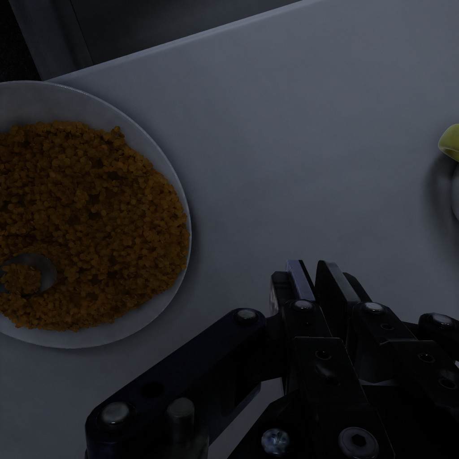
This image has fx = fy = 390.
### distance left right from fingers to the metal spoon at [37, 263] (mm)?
Left: 169 mm.

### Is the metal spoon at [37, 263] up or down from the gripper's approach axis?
Down.

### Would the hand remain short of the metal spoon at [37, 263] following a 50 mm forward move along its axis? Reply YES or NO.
YES.

